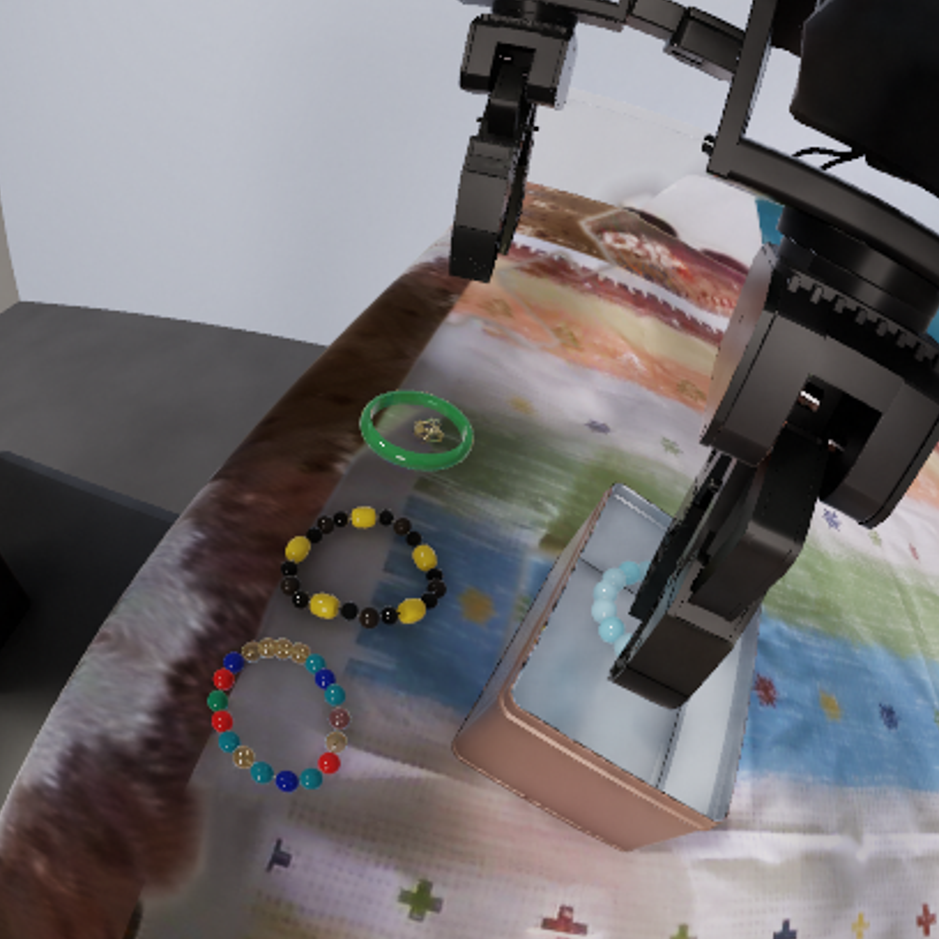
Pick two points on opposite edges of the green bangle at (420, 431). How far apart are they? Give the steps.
Actual span ≈ 7.6 cm
Opposite edges: (361, 412), (471, 448)
Apparent span = sqrt((471 - 361)^2 + (448 - 412)^2) = 116 px
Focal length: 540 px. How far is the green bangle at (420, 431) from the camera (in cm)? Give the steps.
Depth = focal length * actual span / apparent span = 540 * 7.6 / 116 = 35.4 cm
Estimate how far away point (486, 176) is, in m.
0.243
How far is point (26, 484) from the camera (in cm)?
61.1
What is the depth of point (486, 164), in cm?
24.0
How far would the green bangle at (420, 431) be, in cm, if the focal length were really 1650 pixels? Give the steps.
Depth = focal length * actual span / apparent span = 1650 * 7.6 / 116 = 108.1 cm
